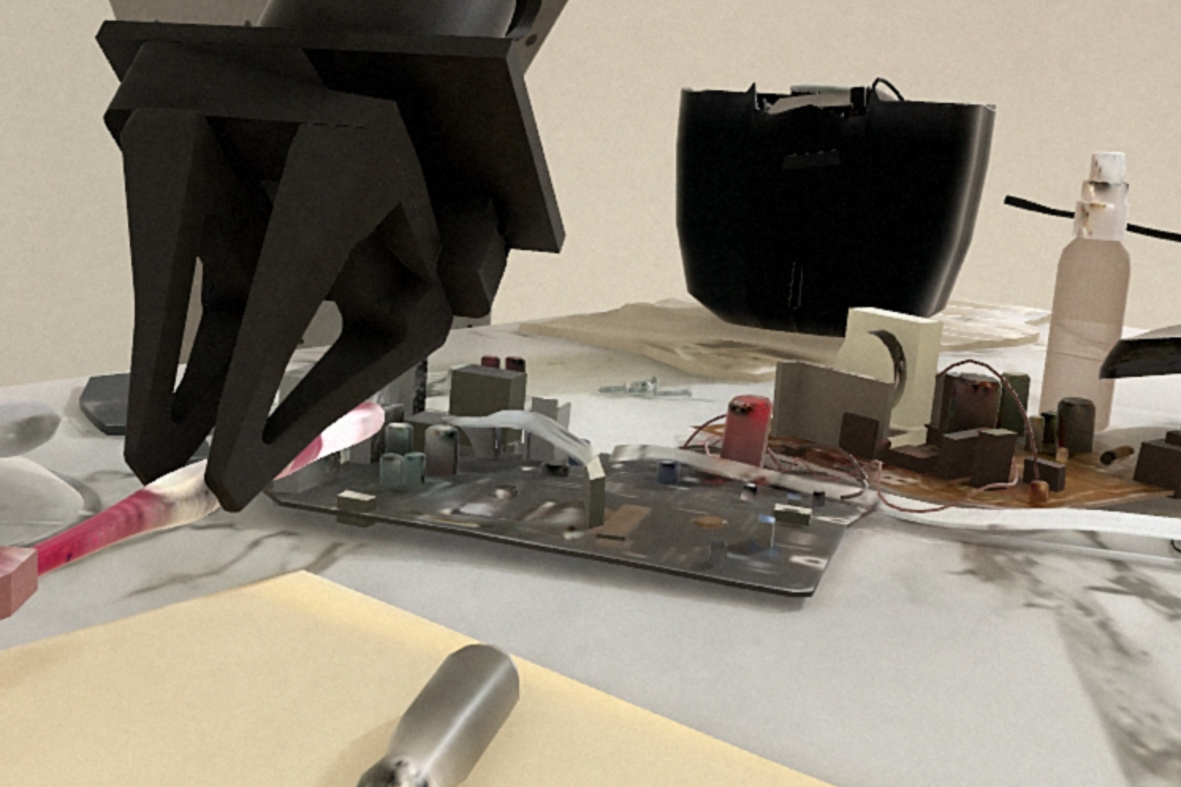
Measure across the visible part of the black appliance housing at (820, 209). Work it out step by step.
Actual span ≈ 17.8 cm
Endpoints: (676, 193), (974, 226)
Span in the image = √((974 - 676)² + (226 - 193)²) = 300 px
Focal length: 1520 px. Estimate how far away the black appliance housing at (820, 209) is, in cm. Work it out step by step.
Distance from the camera = focal length · actual span / span in the image = 1520 · 17.8 / 300 = 90.2 cm
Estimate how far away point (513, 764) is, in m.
0.316
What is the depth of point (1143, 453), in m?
0.591
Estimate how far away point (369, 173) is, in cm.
31.6
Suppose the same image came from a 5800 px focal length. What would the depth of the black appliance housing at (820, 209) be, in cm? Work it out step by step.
Distance from the camera = focal length · actual span / span in the image = 5800 · 17.8 / 300 = 344.1 cm
